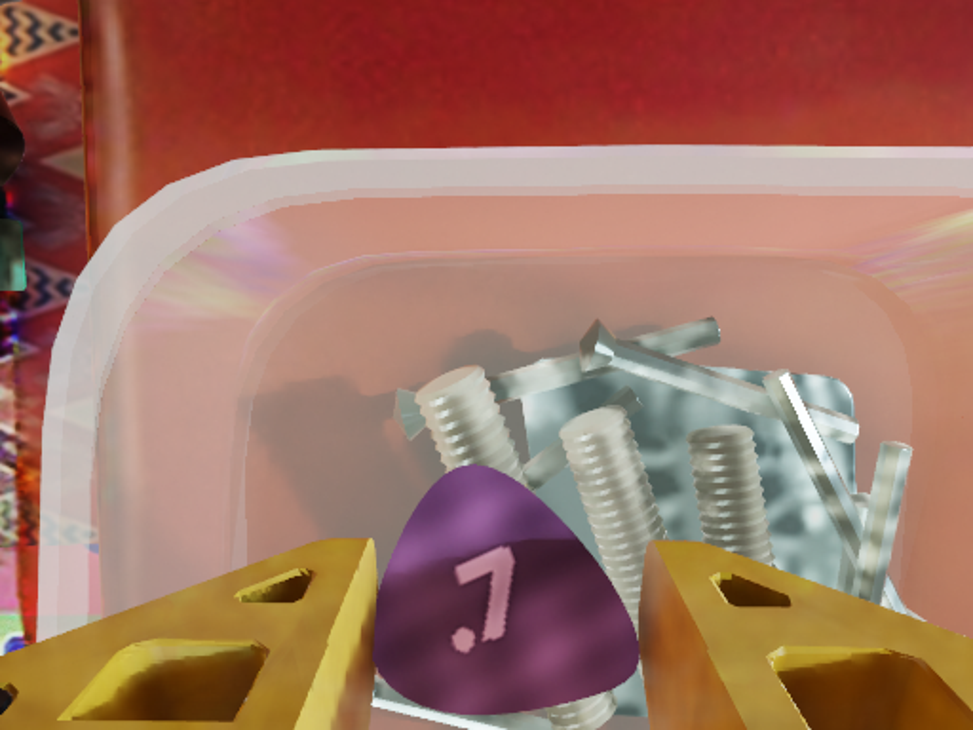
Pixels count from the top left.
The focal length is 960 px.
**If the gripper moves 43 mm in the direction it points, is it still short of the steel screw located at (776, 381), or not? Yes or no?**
No

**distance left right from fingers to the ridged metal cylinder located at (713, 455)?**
For the ridged metal cylinder located at (713, 455): 27 mm right.

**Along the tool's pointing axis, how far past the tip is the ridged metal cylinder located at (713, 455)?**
Looks like 27 mm.

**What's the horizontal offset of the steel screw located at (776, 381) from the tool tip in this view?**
Should be 34 mm right.

